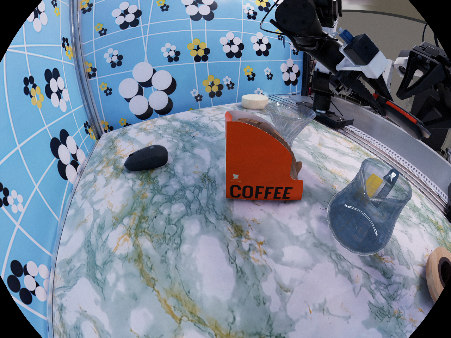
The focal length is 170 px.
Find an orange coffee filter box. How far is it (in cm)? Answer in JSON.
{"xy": [255, 149], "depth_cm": 19.9}
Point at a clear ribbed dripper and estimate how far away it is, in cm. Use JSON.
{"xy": [290, 112], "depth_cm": 36.2}
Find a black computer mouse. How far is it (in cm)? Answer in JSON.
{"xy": [134, 162], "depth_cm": 30.1}
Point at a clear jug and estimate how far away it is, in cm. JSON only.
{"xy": [388, 192], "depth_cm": 15.8}
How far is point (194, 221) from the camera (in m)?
0.222
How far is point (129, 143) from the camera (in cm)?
42.1
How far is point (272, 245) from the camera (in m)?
0.187
